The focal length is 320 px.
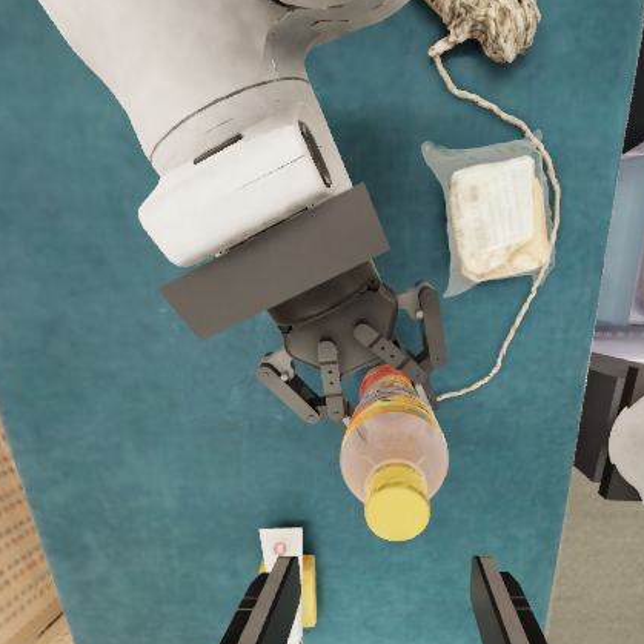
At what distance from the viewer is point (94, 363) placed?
1.427 ft

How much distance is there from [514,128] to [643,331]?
608mm

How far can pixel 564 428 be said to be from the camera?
1.031ft

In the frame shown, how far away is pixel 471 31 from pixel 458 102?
4.6 cm

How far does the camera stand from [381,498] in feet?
0.403

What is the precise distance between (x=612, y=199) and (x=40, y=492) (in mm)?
766

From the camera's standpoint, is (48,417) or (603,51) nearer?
(603,51)

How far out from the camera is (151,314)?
417 millimetres

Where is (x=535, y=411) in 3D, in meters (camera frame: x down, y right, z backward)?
(0.109, 0.258, -0.322)

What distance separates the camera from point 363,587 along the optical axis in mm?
375

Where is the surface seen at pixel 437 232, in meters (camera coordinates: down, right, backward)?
(-0.087, 0.128, -0.346)

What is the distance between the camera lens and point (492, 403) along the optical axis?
0.334 metres

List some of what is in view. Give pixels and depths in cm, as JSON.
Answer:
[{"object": "drink bottle", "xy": [369, 432], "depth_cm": 16.3}]

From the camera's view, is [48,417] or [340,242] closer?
[340,242]

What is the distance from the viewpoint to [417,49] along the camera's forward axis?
34.7 cm

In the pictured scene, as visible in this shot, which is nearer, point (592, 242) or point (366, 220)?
point (366, 220)

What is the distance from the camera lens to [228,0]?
0.159 m
